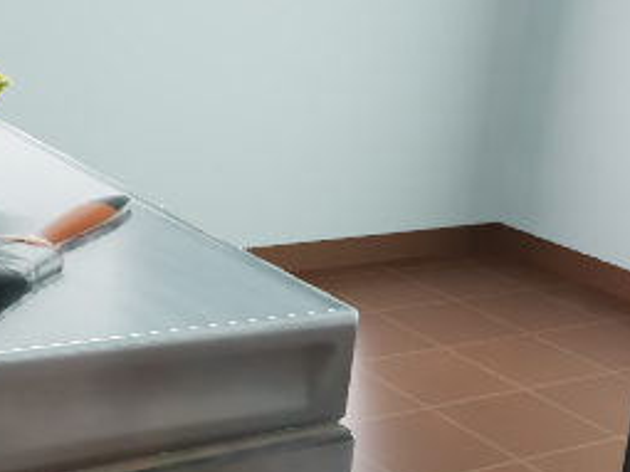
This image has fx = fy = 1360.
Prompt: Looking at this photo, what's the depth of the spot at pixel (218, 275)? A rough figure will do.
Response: around 0.61 meters

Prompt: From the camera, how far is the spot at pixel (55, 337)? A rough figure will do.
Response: around 0.52 meters

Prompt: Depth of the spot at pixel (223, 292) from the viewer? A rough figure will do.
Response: around 0.59 meters

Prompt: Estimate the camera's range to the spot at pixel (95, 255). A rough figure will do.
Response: around 0.62 meters

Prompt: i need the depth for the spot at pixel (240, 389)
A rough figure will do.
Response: around 0.55 meters

